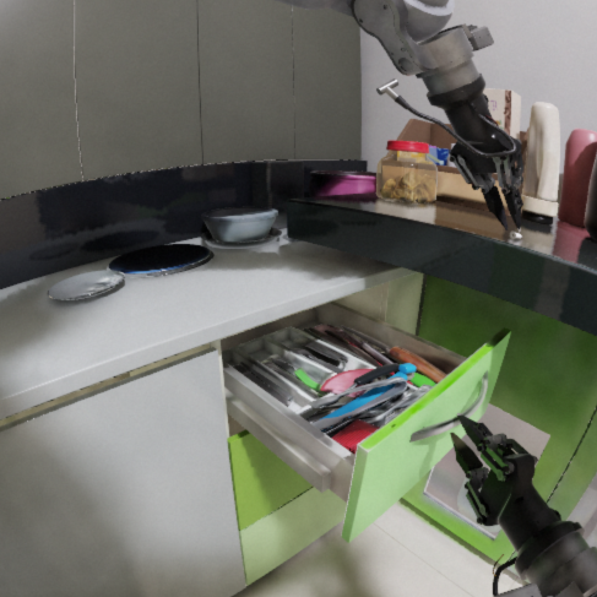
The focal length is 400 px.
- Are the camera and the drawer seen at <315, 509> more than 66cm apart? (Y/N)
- Y
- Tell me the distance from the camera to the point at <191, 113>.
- 86.6cm
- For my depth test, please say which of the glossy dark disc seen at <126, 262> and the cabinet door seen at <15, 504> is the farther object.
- the glossy dark disc
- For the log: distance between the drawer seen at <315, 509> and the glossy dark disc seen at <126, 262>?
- 69.3cm
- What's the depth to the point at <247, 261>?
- 73.8cm
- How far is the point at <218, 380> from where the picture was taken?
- 53.0cm
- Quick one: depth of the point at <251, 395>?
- 53.2cm
